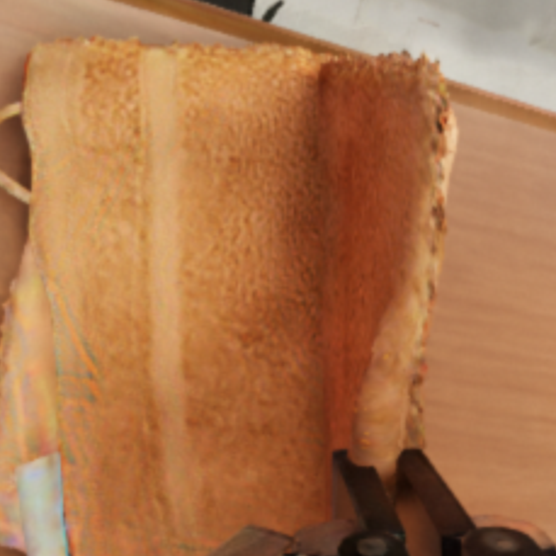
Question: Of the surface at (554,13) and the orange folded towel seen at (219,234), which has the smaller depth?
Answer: The orange folded towel seen at (219,234) is closest.

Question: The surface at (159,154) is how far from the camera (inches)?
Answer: Its depth is about 8.3in.

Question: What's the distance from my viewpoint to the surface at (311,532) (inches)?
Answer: 5.3in.

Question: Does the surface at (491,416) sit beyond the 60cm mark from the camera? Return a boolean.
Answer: False

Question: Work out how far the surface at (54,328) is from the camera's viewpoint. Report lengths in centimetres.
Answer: Estimated at 20.9cm.

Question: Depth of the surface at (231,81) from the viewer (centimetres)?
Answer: Roughly 21.5cm.

